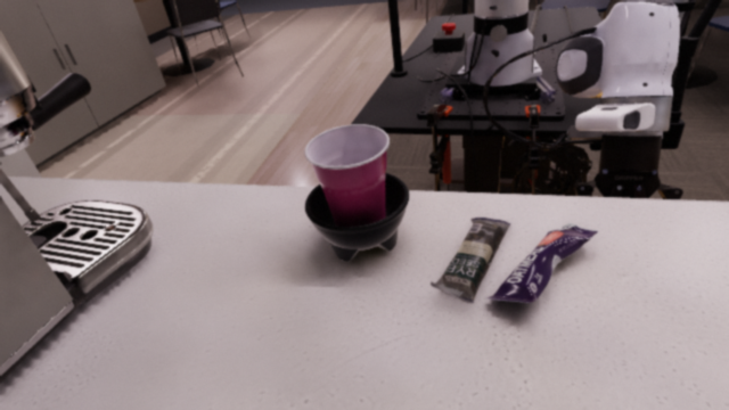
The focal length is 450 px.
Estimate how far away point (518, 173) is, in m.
0.938
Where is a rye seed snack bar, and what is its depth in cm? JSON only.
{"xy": [483, 236], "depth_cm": 50.4}
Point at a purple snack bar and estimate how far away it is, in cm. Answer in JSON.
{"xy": [530, 285], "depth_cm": 42.1}
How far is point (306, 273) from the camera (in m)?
0.515
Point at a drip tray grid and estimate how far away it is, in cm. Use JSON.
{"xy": [95, 242], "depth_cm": 54.2}
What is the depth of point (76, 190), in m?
0.760
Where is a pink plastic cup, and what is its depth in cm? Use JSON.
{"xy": [354, 175], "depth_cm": 45.4}
